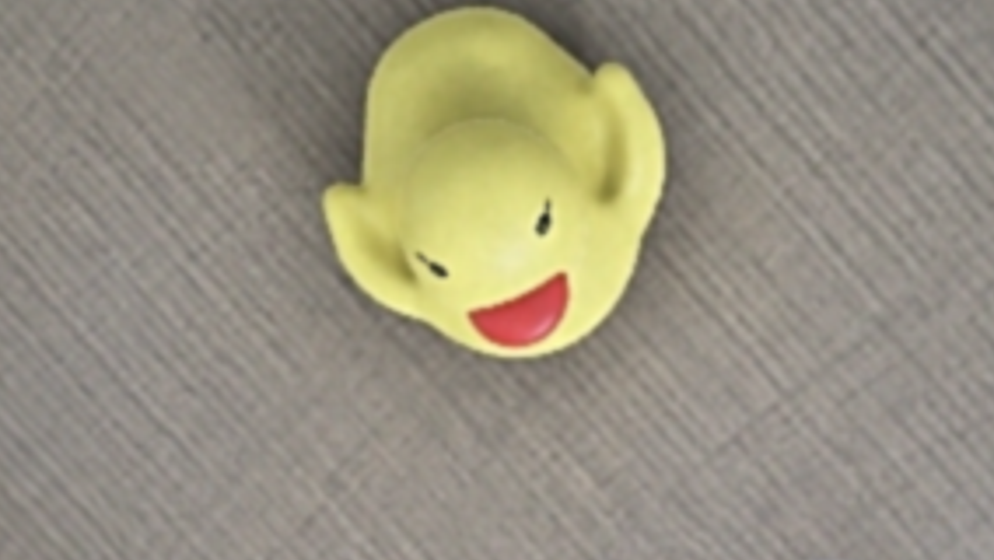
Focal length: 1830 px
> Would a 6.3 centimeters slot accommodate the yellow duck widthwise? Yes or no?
Yes
